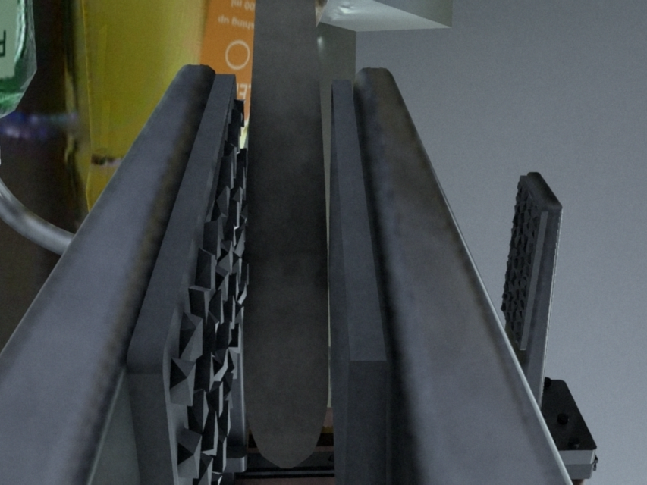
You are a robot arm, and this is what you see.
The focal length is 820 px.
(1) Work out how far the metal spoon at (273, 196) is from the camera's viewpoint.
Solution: 93 millimetres
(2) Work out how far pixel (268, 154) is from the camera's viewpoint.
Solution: 92 millimetres
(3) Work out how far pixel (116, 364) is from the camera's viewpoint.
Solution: 44 millimetres
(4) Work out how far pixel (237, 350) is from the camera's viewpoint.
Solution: 81 millimetres
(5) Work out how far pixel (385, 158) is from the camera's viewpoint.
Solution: 66 millimetres
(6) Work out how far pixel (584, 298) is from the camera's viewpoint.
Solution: 1079 millimetres
